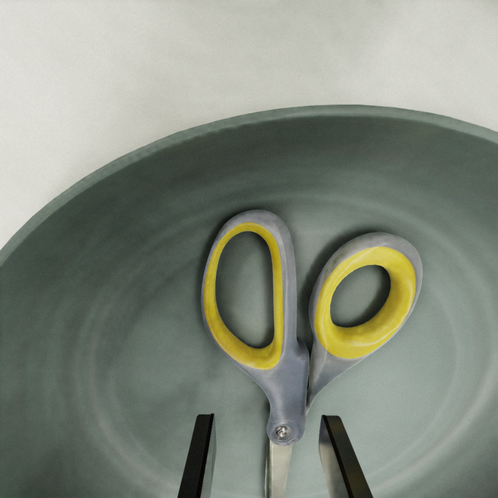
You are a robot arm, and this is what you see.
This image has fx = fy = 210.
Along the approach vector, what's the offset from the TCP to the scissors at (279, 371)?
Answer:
6 mm
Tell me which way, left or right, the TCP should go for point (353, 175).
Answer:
Right
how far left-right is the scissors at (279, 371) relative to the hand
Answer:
Right 6 mm
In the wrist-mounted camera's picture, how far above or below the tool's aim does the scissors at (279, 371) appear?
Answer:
Up 21 mm
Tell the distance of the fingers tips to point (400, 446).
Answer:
102 mm
